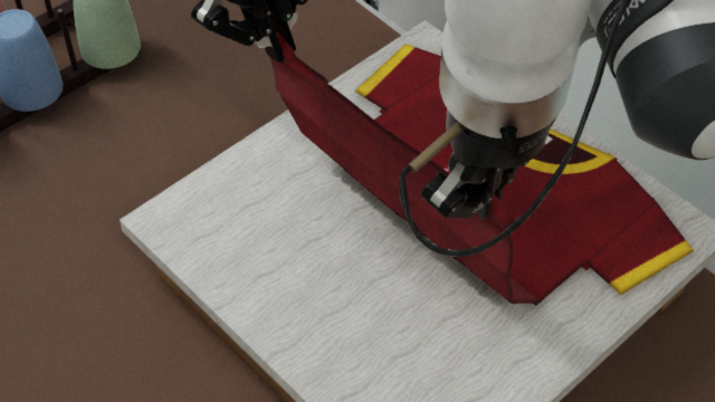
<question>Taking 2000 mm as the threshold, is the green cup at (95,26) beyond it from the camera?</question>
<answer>no</answer>
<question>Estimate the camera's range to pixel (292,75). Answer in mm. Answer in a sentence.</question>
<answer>I'd say 1081 mm.</answer>
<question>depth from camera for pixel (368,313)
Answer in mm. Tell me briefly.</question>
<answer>About 1122 mm.</answer>
